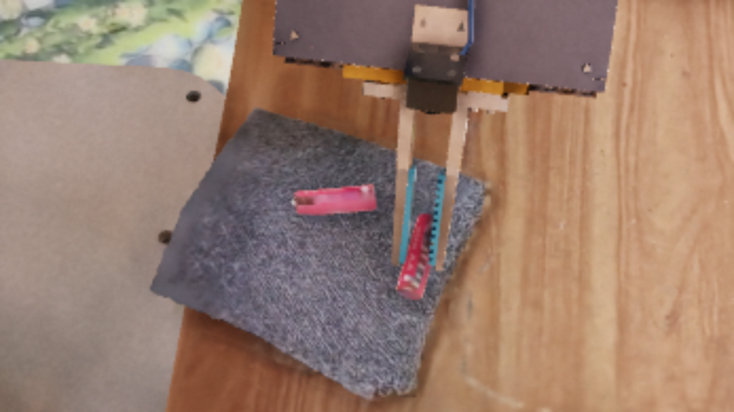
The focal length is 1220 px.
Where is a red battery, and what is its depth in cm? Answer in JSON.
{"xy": [367, 203], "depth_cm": 67.8}
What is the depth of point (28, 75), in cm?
104.5
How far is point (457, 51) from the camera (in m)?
0.57
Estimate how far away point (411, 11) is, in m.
0.58
